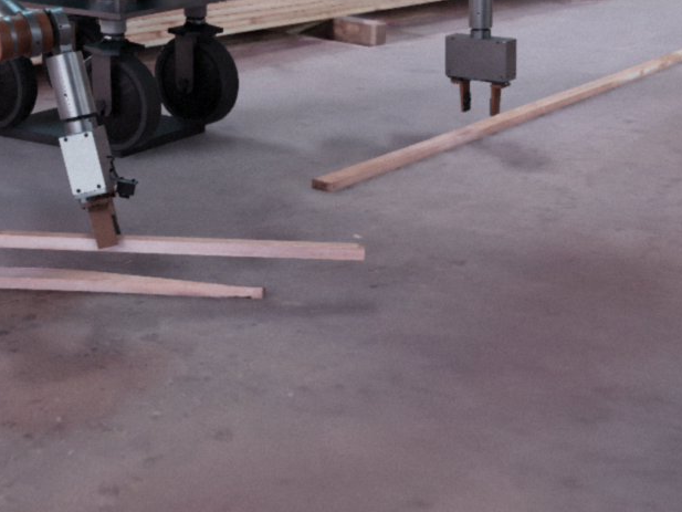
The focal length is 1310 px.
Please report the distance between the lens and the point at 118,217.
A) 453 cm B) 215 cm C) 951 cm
B) 215 cm

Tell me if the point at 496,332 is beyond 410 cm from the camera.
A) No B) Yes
A) No

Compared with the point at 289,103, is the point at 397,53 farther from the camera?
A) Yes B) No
A) Yes

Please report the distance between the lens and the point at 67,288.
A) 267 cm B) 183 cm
B) 183 cm

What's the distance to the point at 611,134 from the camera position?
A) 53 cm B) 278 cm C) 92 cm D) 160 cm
B) 278 cm

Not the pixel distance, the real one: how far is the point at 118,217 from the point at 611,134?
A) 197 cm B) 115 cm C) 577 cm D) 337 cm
B) 115 cm

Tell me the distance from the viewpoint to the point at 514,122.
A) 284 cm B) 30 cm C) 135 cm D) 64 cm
A) 284 cm

